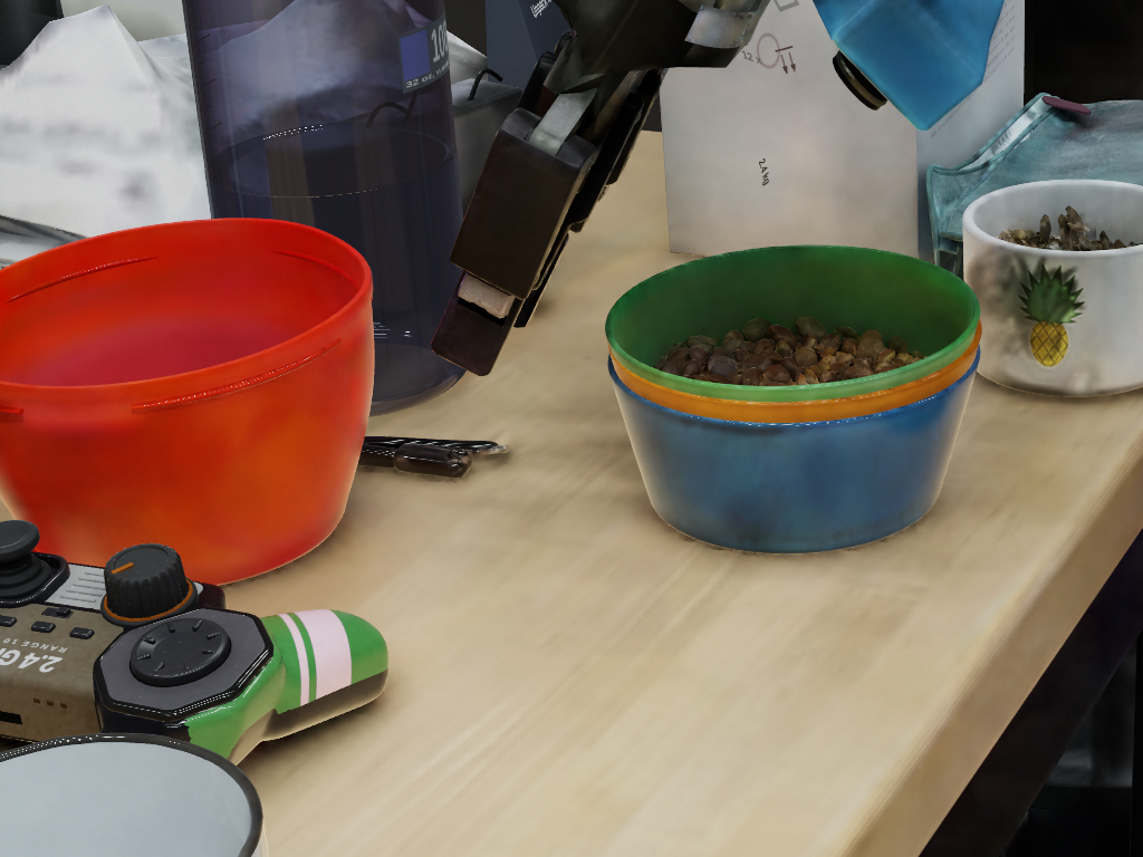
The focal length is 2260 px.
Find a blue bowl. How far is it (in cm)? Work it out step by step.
Pixel: (711, 478)
Endpoints: (635, 456), (954, 447)
Apparent span = √((954 − 635)² + (456 − 447)²) = 319 px
Actual span ≈ 10.0 cm
Distance from the camera = focal length × actual span ÷ apparent span = 2260 × 10.0 ÷ 319 = 70.8 cm
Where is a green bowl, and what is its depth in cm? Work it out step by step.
Pixel: (890, 296)
Endpoints: (604, 323), (977, 323)
Apparent span = 977 − 604 = 373 px
Actual span ≈ 11.9 cm
Distance from the camera = focal length × actual span ÷ apparent span = 2260 × 11.9 ÷ 373 = 72.1 cm
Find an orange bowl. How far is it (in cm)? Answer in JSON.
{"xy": [742, 407], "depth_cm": 67.2}
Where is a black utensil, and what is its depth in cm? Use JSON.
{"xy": [409, 456], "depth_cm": 77.4}
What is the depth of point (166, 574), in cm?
60.6
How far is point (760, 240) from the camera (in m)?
0.943
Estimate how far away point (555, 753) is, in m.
0.608
